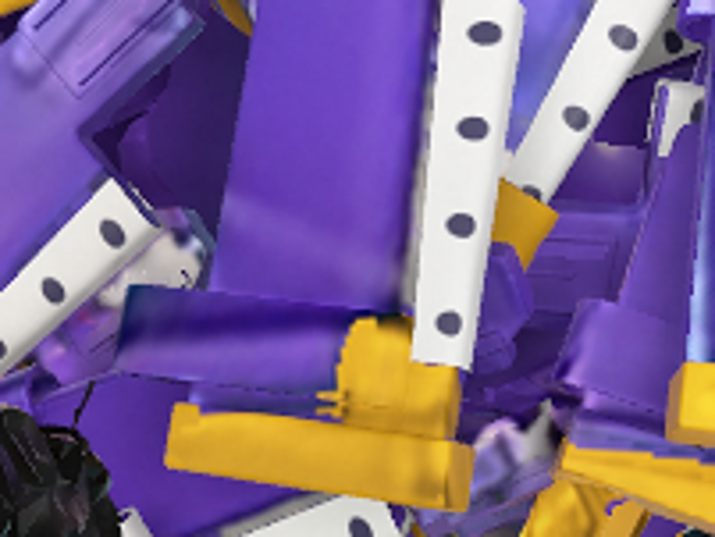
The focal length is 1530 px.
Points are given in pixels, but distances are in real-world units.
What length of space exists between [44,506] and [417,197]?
0.377 feet

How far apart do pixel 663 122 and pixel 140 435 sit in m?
0.08

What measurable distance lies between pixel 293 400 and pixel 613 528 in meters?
0.04

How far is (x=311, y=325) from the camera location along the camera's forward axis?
179mm

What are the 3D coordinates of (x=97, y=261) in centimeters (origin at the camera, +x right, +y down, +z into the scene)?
(-3.5, -0.1, 21.0)

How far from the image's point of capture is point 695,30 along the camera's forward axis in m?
0.19

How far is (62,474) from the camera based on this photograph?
0.240ft

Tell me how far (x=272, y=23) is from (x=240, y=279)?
0.105ft

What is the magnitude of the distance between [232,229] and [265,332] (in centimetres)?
1.4

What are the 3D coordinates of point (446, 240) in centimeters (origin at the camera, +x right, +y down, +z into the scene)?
(1.0, -0.3, 17.7)

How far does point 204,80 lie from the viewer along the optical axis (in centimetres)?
22.6

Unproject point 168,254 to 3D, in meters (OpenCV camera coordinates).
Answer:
(-0.026, -0.002, 0.216)

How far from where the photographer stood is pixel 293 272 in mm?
183

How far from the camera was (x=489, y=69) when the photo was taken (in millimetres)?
179

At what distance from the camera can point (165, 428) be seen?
0.655 ft

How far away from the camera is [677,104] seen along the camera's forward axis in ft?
0.62

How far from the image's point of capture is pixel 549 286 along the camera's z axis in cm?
19.8

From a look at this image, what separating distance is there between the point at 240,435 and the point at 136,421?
0.03 metres
